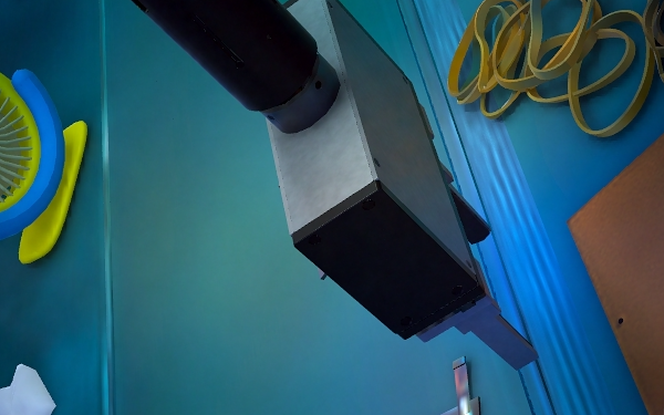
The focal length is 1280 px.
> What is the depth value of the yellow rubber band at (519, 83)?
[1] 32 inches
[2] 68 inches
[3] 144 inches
[1]
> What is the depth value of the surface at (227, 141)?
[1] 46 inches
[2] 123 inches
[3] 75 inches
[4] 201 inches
[1]
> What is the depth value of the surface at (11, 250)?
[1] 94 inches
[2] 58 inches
[2]
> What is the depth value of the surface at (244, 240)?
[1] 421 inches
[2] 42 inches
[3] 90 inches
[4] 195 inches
[2]
